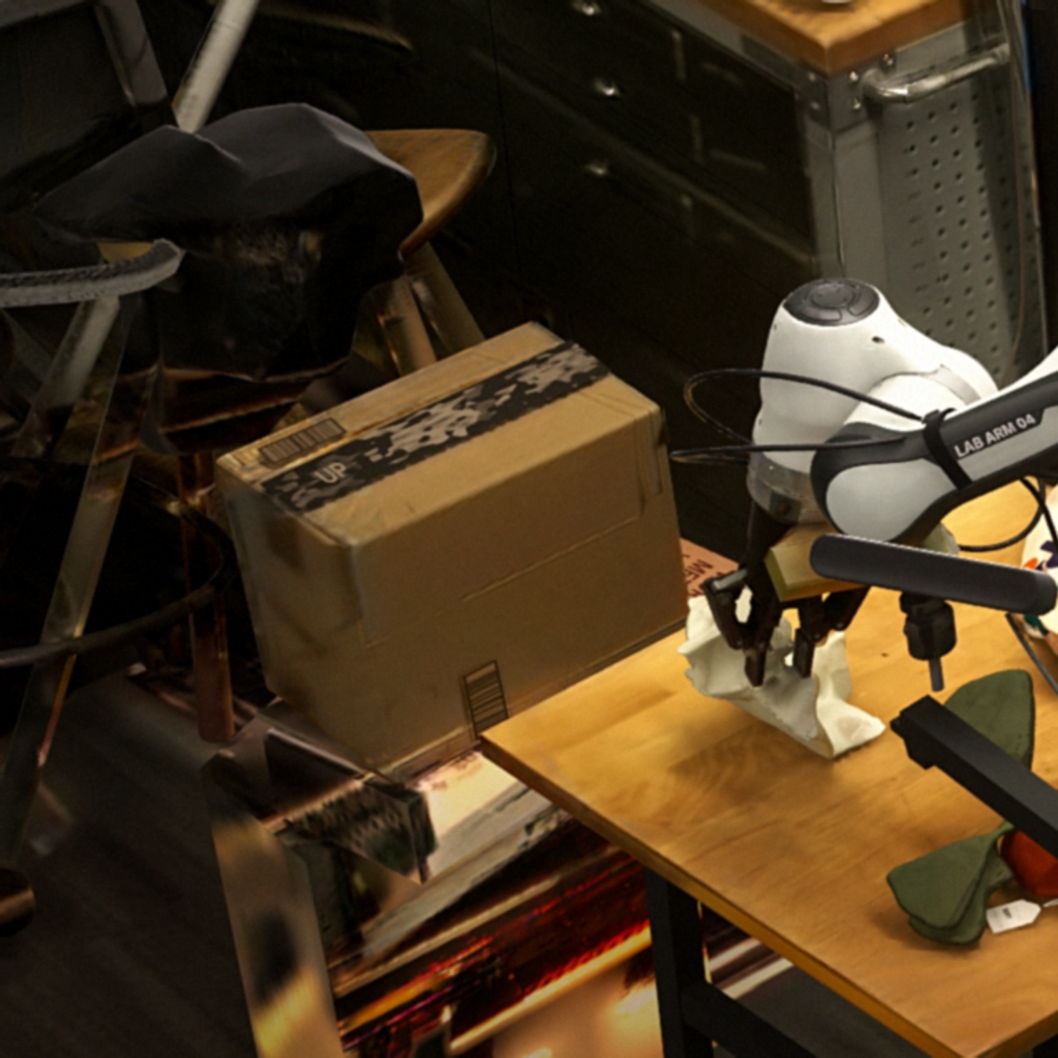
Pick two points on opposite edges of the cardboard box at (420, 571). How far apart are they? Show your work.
Actual size ≈ 40.8 cm
Edge pixels: (256, 643), (667, 463)
Size in the image = √((667 − 256)² + (643 − 463)²) = 449 px
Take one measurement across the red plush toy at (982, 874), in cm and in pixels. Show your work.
Actual size ≈ 7.3 cm
Edge pixels: (967, 839), (1006, 929)
Size in the image = √((1006 − 967)² + (929 − 839)²) = 98 px
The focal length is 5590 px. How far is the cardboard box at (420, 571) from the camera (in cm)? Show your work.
Distance = focal length × actual size / size in the image = 5590 × 40.8 / 449 = 508.0 cm
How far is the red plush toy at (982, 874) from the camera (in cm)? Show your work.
Distance = focal length × actual size / size in the image = 5590 × 7.3 / 98 = 416.4 cm
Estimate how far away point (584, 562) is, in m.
4.972
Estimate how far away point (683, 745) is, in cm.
438.7
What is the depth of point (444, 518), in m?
4.860
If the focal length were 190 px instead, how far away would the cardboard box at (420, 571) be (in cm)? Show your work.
Distance = focal length × actual size / size in the image = 190 × 40.8 / 449 = 17.3 cm
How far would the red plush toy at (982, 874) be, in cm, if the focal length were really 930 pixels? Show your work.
Distance = focal length × actual size / size in the image = 930 × 7.3 / 98 = 69.3 cm
